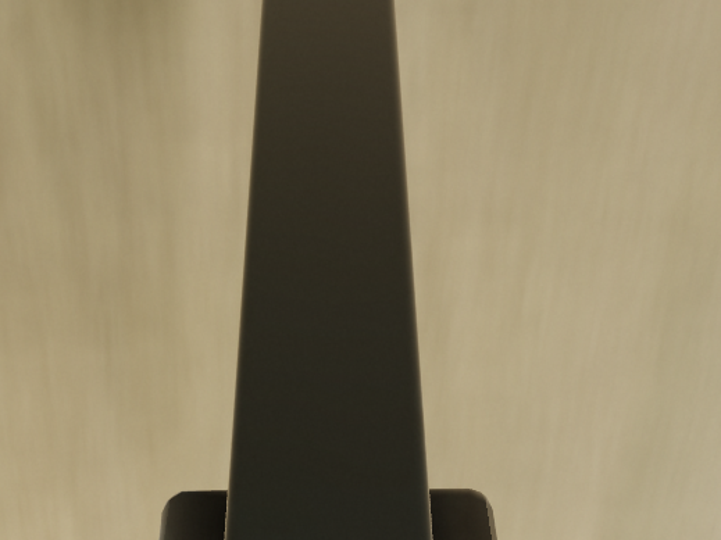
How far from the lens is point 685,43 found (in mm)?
369

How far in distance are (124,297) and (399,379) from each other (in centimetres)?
26.9

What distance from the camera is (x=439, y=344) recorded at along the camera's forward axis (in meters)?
0.421

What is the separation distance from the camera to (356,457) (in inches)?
5.43

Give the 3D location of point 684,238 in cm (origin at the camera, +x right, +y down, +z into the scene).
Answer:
(6.8, -0.7, 40.1)

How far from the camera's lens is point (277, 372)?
0.481 feet

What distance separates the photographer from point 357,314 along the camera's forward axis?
0.504 feet

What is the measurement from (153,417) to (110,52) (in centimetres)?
10.1

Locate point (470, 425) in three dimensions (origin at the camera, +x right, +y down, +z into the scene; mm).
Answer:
(25, 36, 438)

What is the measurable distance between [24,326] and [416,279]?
0.087 m

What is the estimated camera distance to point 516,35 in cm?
36.7

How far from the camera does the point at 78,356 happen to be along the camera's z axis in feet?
1.382

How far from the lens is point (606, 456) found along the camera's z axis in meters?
0.445

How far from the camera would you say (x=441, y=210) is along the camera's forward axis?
1.297ft

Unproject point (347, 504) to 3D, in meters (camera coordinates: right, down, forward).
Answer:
(-0.001, 0.017, 0.133)
